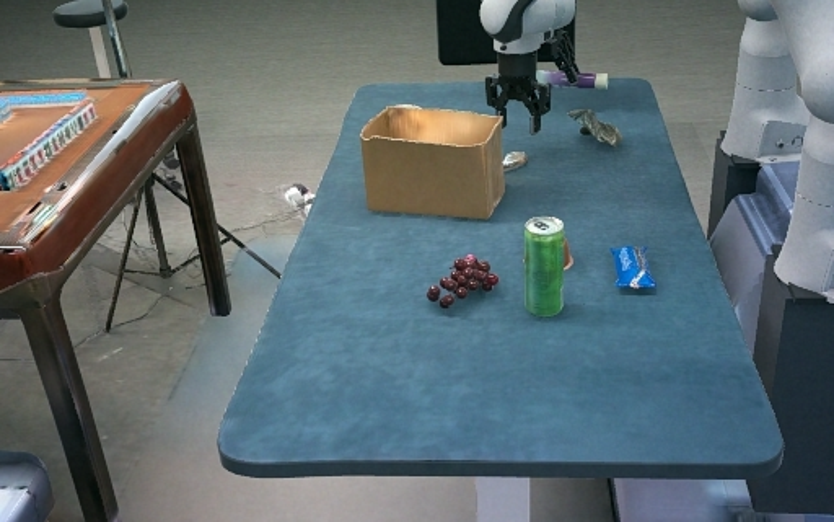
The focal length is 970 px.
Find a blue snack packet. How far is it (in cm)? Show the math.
Location: (629, 260)
Edges: (615, 270), (647, 264)
Size in the image = √((647 − 615)² + (270 − 264)²) = 33 px
Actual size ≈ 5.0 cm
Depth = focal length × actual size ÷ size in the image = 970 × 5.0 ÷ 33 = 147.0 cm
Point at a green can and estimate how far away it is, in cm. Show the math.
Location: (549, 243)
Edges: (544, 217), (544, 318)
Size in the image = 318 − 217 = 101 px
Actual size ≈ 15.2 cm
Depth = focal length × actual size ÷ size in the image = 970 × 15.2 ÷ 101 = 146.0 cm
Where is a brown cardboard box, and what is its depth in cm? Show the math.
Location: (424, 152)
Edges: (363, 158), (502, 166)
Size in the image = √((502 − 363)² + (166 − 158)²) = 139 px
Actual size ≈ 25.8 cm
Depth = focal length × actual size ÷ size in the image = 970 × 25.8 ÷ 139 = 180.0 cm
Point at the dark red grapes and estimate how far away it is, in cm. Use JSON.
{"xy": [466, 281], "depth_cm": 148.9}
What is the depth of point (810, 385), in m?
1.54
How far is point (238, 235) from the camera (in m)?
3.40
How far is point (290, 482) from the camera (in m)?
2.27
